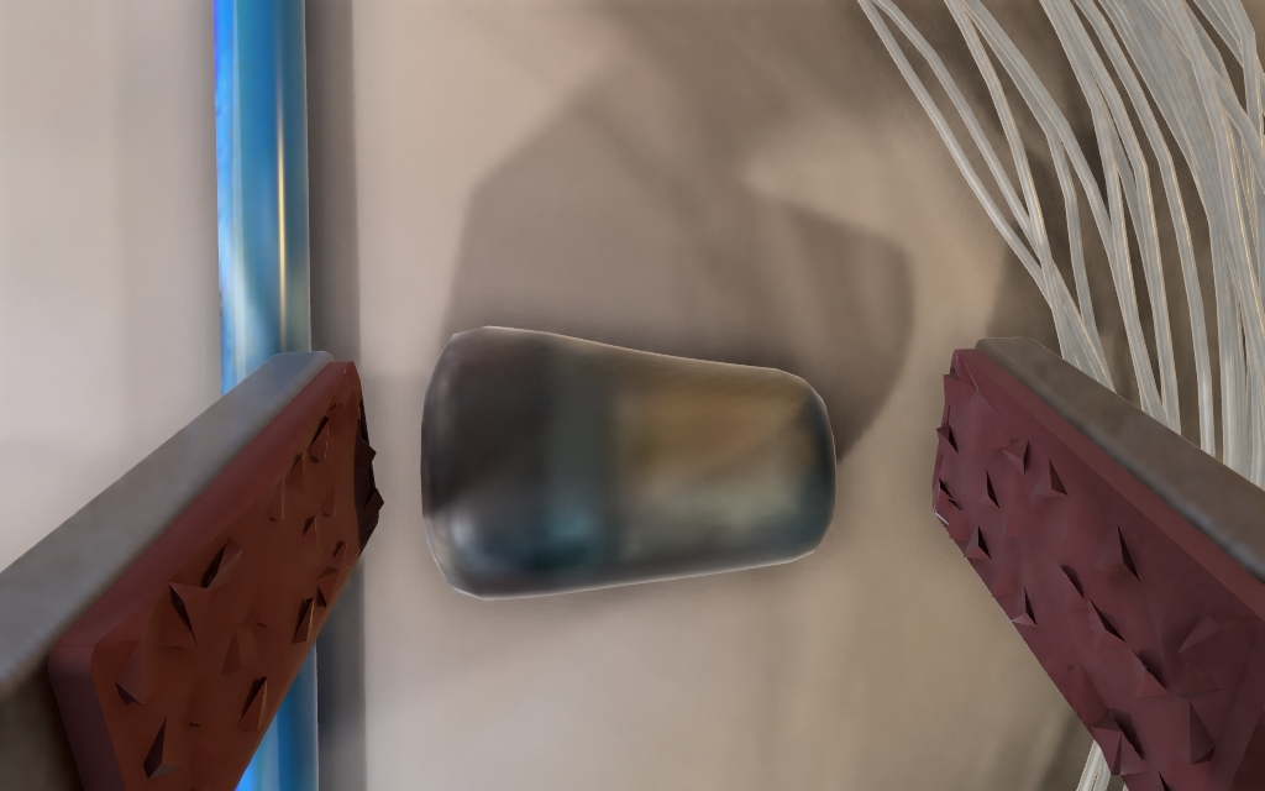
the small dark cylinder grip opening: 2 centimeters
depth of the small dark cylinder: 7 centimeters
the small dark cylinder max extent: 4 centimeters
